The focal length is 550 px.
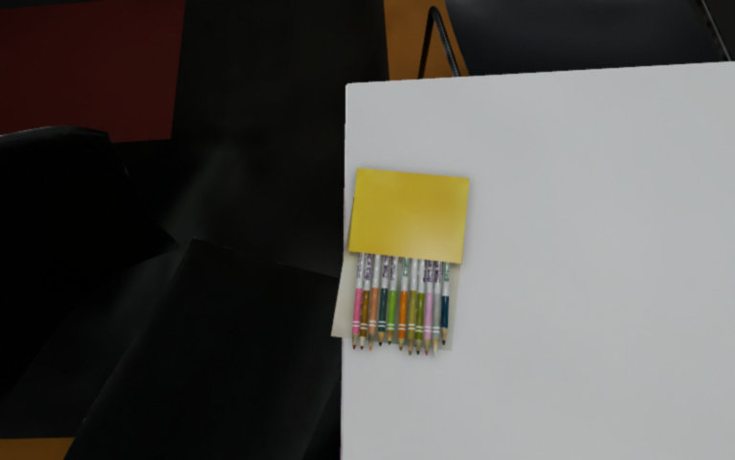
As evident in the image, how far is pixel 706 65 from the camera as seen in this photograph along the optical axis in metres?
0.611

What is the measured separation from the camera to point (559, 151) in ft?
1.949

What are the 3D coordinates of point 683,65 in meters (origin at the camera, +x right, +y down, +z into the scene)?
(0.355, -0.184, 0.613)

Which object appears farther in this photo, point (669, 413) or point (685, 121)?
point (685, 121)

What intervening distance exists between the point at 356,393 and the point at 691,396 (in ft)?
1.021

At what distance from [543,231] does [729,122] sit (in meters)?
0.238

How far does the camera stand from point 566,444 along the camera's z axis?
0.501 metres

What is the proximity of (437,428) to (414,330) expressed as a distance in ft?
0.309

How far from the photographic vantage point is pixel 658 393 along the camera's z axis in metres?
0.508

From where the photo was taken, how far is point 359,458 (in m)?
0.514

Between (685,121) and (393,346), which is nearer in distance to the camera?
(393,346)

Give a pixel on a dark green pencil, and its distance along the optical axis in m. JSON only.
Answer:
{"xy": [384, 301], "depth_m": 0.551}

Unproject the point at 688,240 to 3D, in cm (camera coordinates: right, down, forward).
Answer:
(32.4, 1.0, 55.0)

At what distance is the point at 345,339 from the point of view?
55.0 cm

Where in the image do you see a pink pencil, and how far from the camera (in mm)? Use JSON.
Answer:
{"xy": [427, 346], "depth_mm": 533}

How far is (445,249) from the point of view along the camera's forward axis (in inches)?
22.04

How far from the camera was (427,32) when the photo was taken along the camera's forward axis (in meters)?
1.108

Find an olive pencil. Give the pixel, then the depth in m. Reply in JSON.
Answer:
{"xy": [422, 268], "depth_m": 0.557}

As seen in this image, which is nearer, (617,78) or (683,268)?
(683,268)

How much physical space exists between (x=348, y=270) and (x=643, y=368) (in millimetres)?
299

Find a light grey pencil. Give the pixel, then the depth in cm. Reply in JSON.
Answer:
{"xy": [435, 291], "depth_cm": 54.9}
